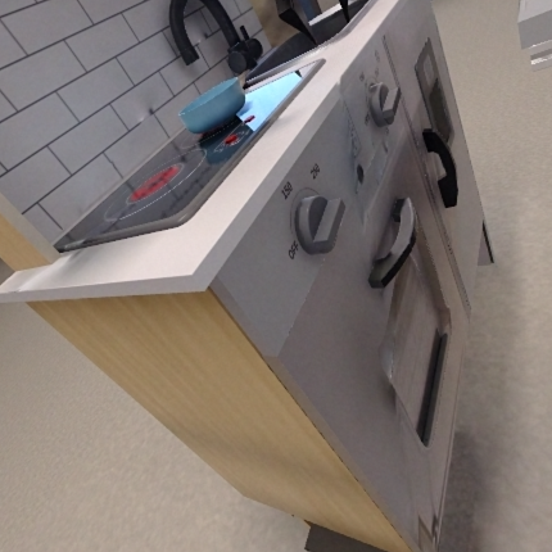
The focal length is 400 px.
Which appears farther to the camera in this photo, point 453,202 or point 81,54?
point 453,202

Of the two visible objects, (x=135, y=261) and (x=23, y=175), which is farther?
(x=23, y=175)

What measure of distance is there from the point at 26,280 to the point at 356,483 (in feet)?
1.060

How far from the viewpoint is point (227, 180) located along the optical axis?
0.265 m

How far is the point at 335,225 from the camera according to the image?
261mm

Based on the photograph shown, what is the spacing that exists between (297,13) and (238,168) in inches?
15.75

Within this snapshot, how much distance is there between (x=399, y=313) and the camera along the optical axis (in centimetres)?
43.3

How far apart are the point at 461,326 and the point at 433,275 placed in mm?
125

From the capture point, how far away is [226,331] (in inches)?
9.46

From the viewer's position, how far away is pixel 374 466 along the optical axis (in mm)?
329

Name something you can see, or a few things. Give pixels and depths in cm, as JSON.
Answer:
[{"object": "grey oven knob", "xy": [384, 104], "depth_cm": 37.4}, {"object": "blue bowl", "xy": [212, 116], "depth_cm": 37.3}, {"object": "cabinet door", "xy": [462, 199], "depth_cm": 65.5}, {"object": "oven door", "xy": [360, 333], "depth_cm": 32.5}]

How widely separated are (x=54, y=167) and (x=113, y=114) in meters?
0.103

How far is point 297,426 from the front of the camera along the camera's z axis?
303 mm

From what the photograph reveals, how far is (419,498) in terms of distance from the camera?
0.403 metres

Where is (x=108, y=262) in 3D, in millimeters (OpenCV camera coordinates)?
(-110, -9, 257)

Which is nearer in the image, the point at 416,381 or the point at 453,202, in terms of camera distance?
the point at 416,381

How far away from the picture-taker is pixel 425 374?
485 mm

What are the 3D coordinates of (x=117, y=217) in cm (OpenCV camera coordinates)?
(-13.0, -4.8, 31.9)
